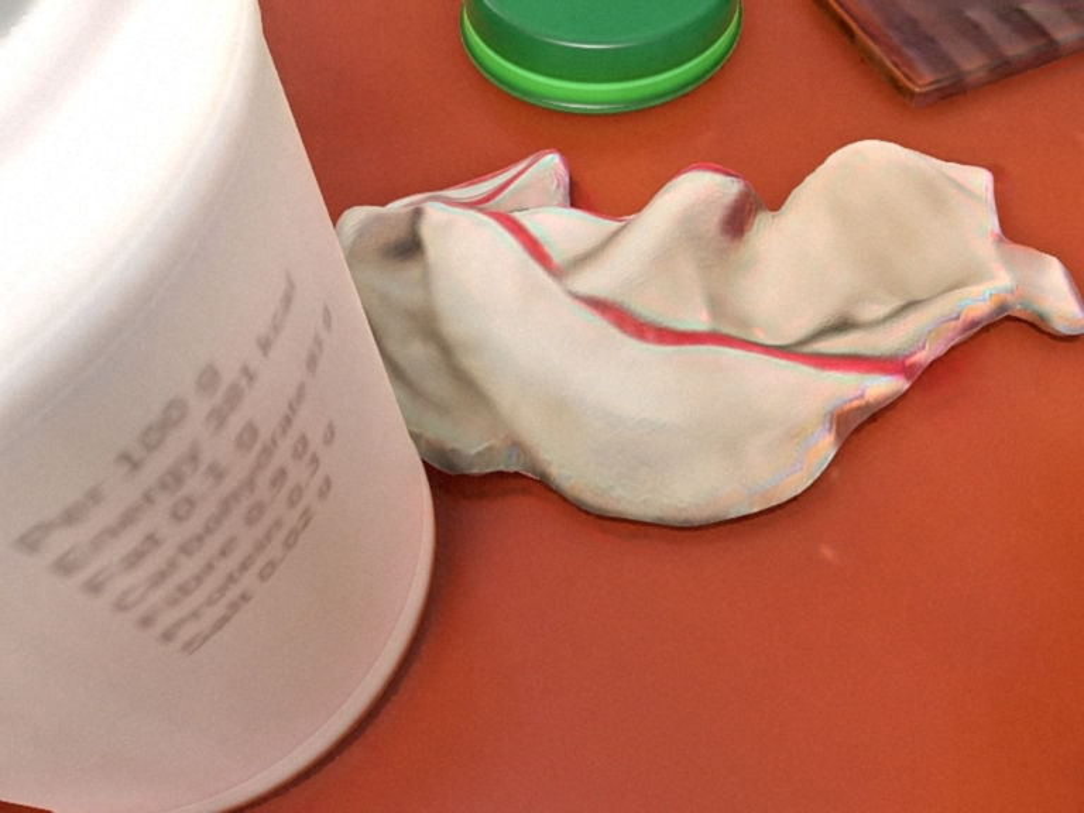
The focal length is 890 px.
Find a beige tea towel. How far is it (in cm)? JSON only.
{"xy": [510, 305], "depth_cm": 23.9}
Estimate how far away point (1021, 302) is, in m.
0.259
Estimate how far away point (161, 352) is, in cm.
9.6
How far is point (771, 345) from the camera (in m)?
0.246
